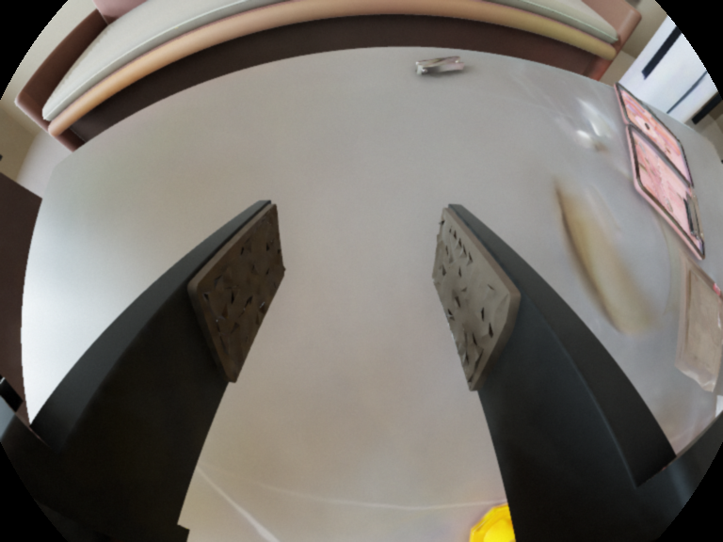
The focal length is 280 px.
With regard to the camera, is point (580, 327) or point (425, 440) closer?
point (580, 327)

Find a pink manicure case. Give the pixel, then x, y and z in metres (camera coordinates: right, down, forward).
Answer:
(631, 123), at (0.295, -0.161, 0.165)

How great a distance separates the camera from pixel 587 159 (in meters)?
0.161

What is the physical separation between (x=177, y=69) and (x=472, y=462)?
1065 millimetres

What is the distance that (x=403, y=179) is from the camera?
0.506 ft

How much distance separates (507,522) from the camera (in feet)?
0.308

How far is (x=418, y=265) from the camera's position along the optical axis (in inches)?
5.56

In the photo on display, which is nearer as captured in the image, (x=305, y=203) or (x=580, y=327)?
(x=580, y=327)

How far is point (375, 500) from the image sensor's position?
0.111m

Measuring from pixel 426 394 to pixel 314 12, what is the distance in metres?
0.765

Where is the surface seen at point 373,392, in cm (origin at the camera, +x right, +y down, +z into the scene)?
(0.6, 6.0, 12.6)

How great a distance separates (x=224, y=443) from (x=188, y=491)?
0.055 metres

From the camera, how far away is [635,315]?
5.08 inches

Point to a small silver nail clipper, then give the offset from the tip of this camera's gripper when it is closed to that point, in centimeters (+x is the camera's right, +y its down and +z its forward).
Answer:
(438, 64), offset (6.3, -15.9, 9.2)

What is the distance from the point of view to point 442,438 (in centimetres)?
11.9

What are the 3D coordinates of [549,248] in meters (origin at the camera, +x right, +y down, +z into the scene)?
(0.116, -0.014, 0.142)

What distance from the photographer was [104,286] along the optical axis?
0.466 ft

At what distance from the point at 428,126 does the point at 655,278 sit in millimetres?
227

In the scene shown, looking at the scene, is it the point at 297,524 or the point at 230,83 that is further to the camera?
the point at 230,83
